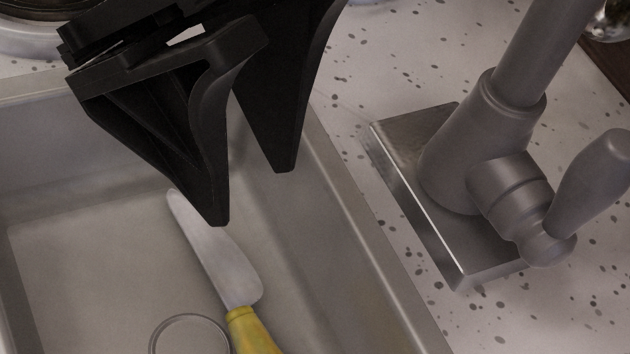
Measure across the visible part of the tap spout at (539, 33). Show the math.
Real span: about 2.1 cm
Opposite edges: (521, 22), (569, 53)
Apparent span = sqrt((569 - 521)^2 + (53 - 22)^2) = 57 px
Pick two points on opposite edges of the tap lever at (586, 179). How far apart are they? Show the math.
Real span: about 2.1 cm
Opposite edges: (570, 163), (612, 205)
Apparent span = sqrt((612 - 570)^2 + (205 - 163)^2) = 59 px
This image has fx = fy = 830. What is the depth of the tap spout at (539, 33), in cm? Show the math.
Distance = focal length * real span / apparent span = 830 * 2.1 / 57 = 30.6 cm
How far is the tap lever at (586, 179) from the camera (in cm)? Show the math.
Distance = focal length * real span / apparent span = 830 * 2.1 / 59 = 29.5 cm
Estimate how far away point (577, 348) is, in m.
0.36
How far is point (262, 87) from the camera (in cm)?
34.7
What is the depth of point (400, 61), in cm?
44.7
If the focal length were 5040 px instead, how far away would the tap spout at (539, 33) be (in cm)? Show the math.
Distance = focal length * real span / apparent span = 5040 * 2.1 / 57 = 185.7 cm
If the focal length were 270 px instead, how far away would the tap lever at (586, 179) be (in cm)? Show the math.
Distance = focal length * real span / apparent span = 270 * 2.1 / 59 = 9.6 cm
